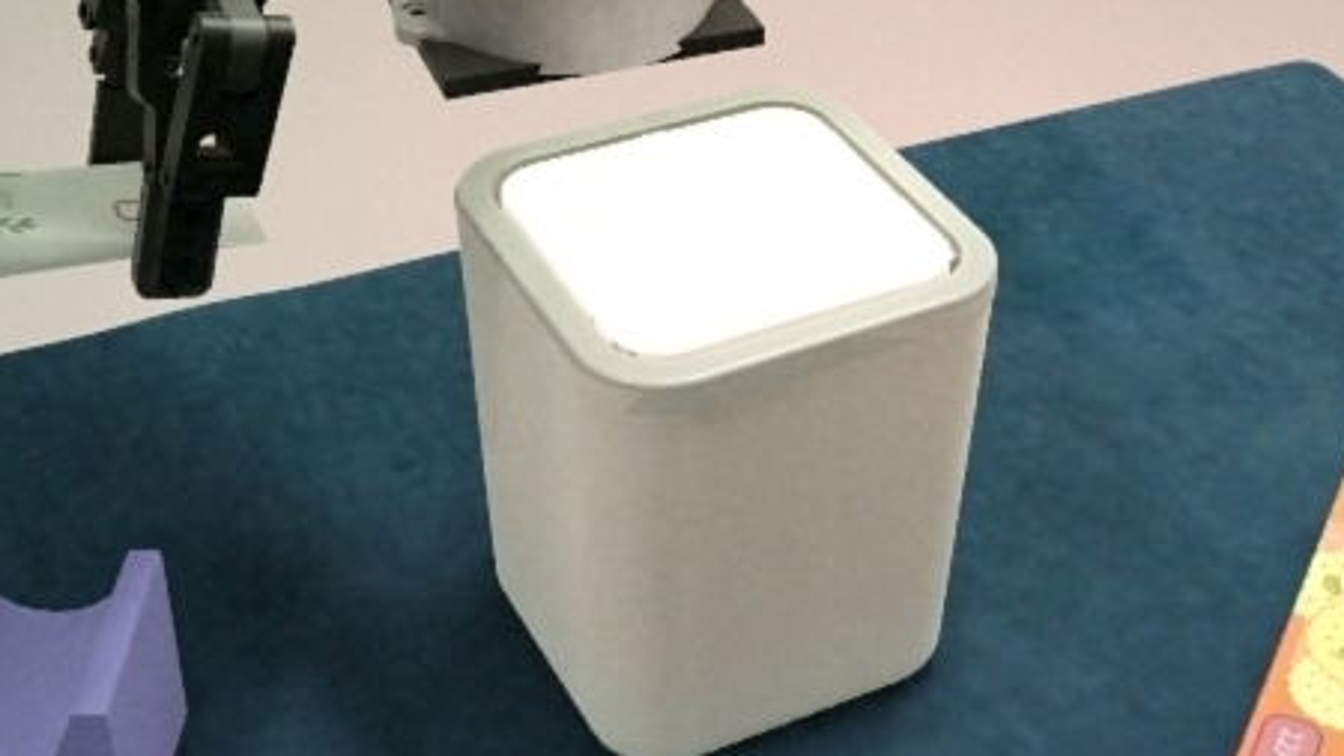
Seen from the camera, the white bin at pixel 631,270 lies at a depth of twenty-seven inches.
Edge to edge, the white bin at pixel 631,270 spans about seven inches.
The distance between the camera and the purple holder at pixel 46,718 comes out to twenty-six inches.
